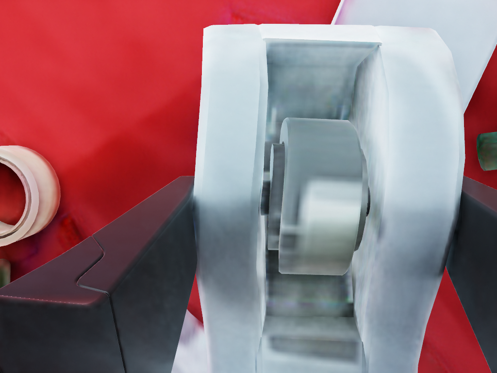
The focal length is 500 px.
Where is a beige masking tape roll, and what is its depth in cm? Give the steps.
Position in the image: (42, 188)
Edges: (30, 149), (30, 235)
Apparent span = 235 − 149 = 86 px
Actual span ≈ 3.3 cm
Depth = focal length × actual span / apparent span = 500 × 3.3 / 86 = 19.2 cm
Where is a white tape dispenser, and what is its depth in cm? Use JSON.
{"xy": [278, 141], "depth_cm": 12.7}
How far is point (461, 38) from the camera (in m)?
0.152
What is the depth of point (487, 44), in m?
0.152
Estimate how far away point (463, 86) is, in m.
0.154
